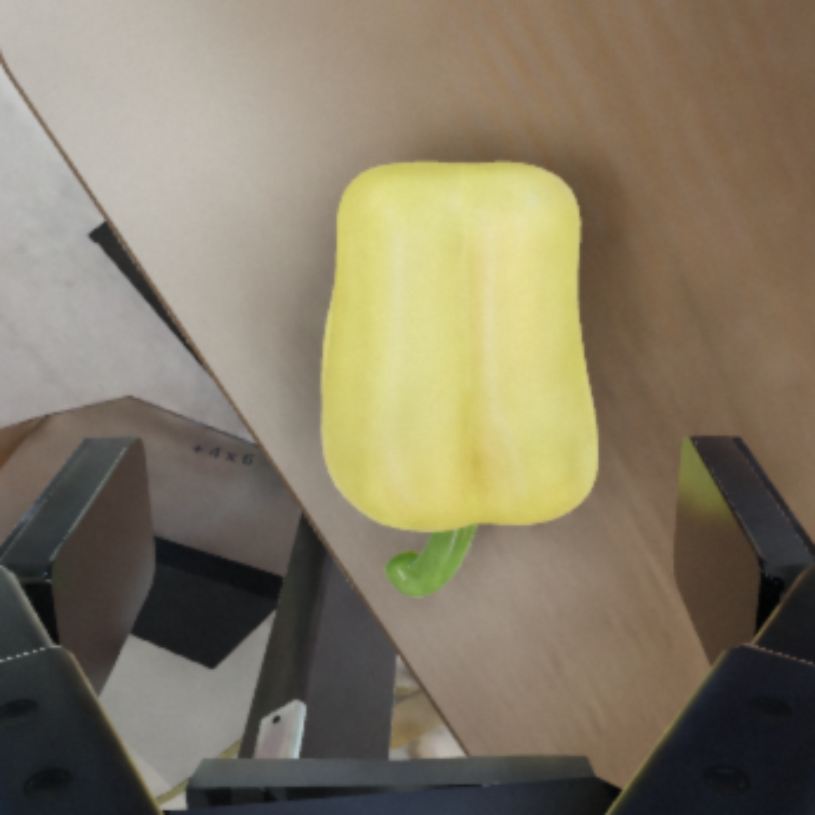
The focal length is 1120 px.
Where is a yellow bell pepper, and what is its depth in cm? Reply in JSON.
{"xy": [451, 382], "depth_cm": 16.6}
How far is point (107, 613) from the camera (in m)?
0.132
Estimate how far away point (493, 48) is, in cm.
18.9
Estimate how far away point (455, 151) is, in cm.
19.5
